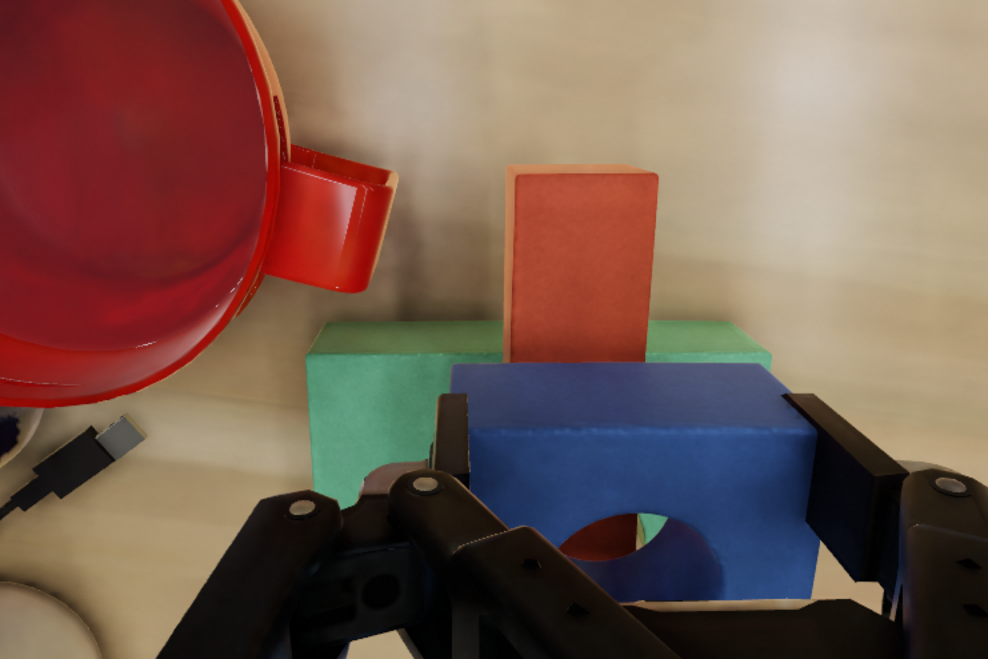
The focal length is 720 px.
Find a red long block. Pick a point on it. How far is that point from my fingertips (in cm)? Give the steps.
Where the fingertips would meet: at (616, 418), depth ~ 16.5 cm
Red long block: at (588, 278), depth ~ 18.8 cm
Forward = object depth - fingertip depth = 18.8 - 16.5 = 2.3 cm
Right of the fingertips ~ -0.2 cm
Down from the fingertips ~ -3.3 cm
Distance = sqrt(forward**2 + right**2 + down**2) = sqrt(2.3**2 + (-0.2)**2 + (-3.3)**2) = 4.0 cm
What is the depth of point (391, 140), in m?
0.250
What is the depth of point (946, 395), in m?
0.275
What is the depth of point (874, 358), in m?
0.271
